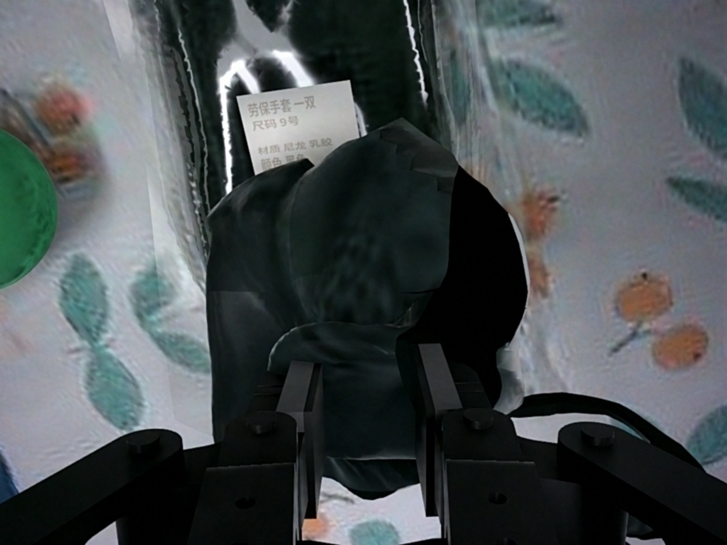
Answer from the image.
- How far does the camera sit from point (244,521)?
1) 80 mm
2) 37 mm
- 1
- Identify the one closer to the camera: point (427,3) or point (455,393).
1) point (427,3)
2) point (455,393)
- 2
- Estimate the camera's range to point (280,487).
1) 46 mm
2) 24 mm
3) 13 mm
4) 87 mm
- 4
